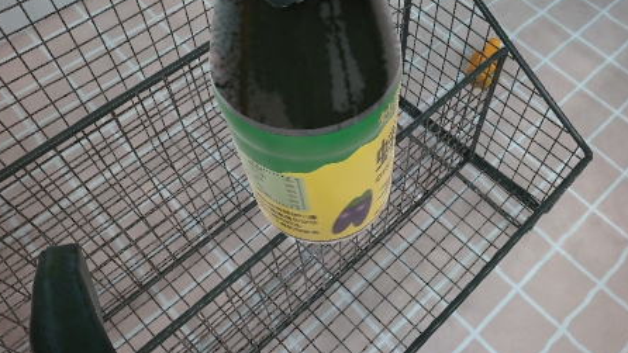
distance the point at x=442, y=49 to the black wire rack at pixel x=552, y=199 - 0.247m
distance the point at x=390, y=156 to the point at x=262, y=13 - 0.081m
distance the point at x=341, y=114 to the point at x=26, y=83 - 0.432m
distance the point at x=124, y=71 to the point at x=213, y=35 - 0.380m
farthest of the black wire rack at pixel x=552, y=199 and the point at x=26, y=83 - The point at x=26, y=83
